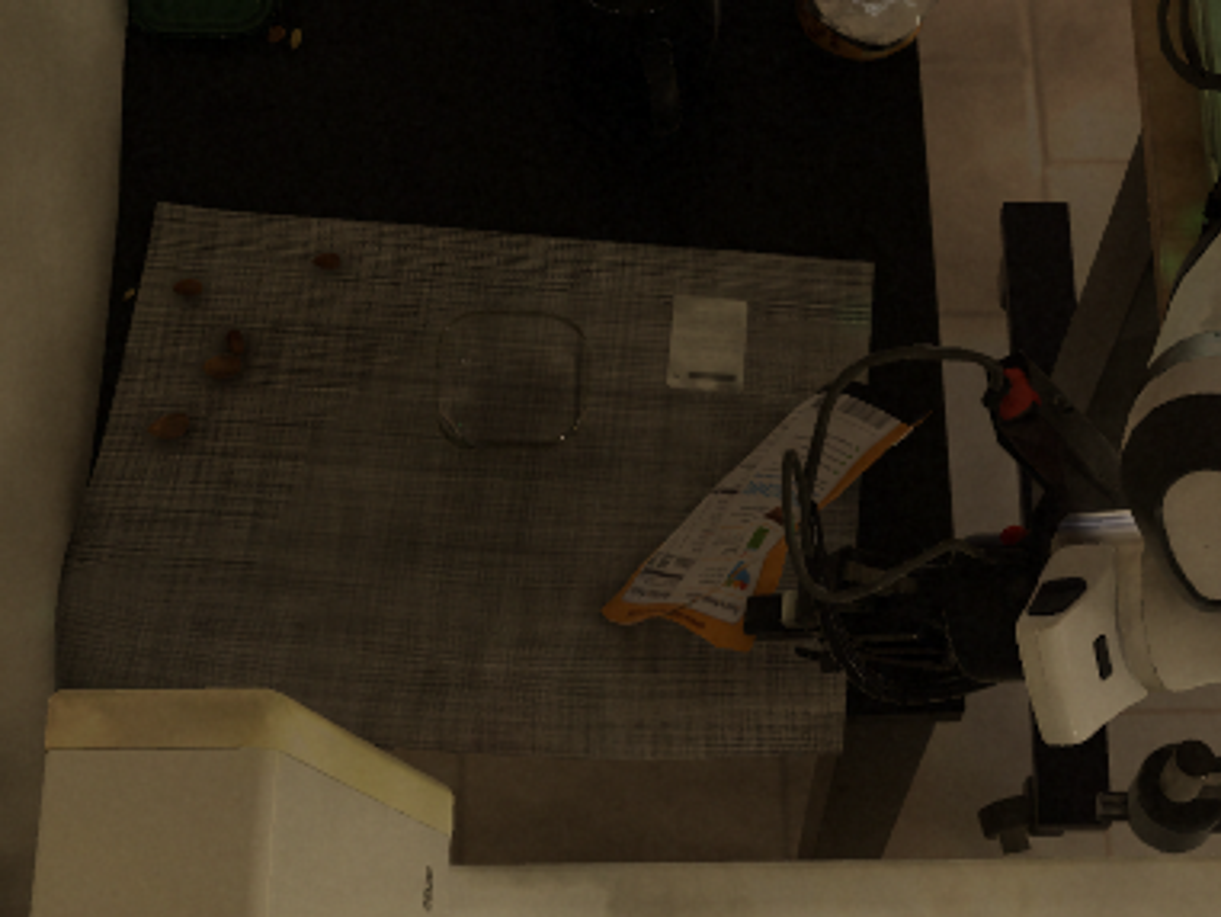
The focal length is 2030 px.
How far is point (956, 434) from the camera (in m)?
2.04
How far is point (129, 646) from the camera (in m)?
1.14
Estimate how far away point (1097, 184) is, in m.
2.15
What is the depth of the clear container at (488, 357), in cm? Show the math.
Actual size ≈ 9.2 cm
Edges: (433, 381), (592, 381)
Size in pixels = 592 - 433 = 159 px
Distance from the camera = focal length * actual size / size in pixels = 2030 * 9.2 / 159 = 117.5 cm
